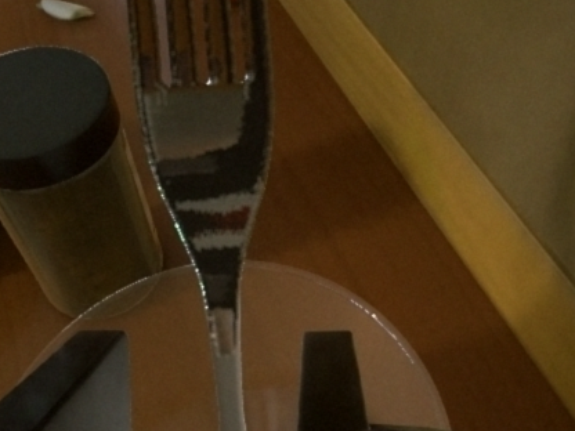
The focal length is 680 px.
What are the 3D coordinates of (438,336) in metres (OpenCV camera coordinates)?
(0.052, 0.041, 0.232)

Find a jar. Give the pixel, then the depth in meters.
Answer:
[111,223], 0.206 meters

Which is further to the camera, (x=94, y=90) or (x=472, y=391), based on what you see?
(x=472, y=391)

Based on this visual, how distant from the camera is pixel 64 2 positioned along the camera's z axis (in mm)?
347

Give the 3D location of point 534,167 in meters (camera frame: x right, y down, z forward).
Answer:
(0.072, -0.014, 0.195)

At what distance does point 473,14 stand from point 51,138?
125 mm

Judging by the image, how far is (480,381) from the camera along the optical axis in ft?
0.727

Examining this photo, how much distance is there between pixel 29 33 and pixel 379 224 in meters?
0.203

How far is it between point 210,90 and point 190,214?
0.071 feet

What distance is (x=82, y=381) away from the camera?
8.0 cm

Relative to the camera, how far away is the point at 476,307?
0.781 feet

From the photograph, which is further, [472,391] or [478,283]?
[478,283]

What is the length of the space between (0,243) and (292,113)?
0.129 metres

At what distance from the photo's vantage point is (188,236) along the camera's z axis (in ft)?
0.383

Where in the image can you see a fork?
[196, 133]

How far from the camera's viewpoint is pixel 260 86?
0.110m

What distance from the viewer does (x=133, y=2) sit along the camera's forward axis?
9.8 centimetres

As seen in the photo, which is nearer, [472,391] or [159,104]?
[159,104]

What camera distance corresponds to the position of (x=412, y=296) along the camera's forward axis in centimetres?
24.2
